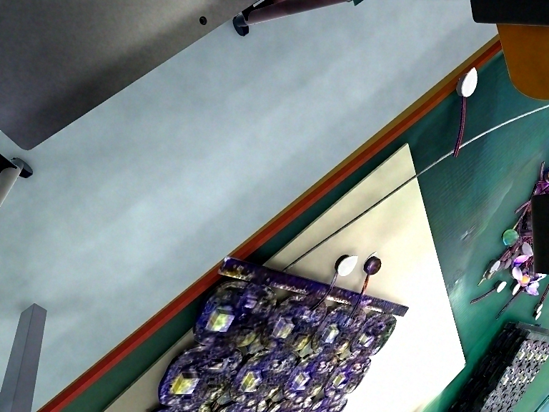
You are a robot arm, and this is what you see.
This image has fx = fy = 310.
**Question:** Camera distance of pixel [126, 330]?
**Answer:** 97.6 cm

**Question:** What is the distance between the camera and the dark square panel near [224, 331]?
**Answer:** 9.4 cm

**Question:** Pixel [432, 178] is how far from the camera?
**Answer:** 12.8 cm

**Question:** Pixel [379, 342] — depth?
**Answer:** 14.9 cm

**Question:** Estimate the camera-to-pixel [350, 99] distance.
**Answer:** 106.1 cm

